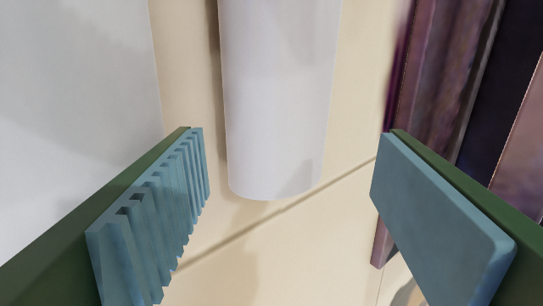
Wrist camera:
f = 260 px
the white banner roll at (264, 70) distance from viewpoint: 3.8 inches
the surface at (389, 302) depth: 19.6 inches
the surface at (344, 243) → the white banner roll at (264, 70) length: 9.4 inches
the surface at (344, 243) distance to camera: 11.0 inches
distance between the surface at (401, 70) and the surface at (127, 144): 9.4 inches
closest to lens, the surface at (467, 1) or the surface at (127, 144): The surface at (127, 144)
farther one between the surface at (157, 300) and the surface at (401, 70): The surface at (401, 70)
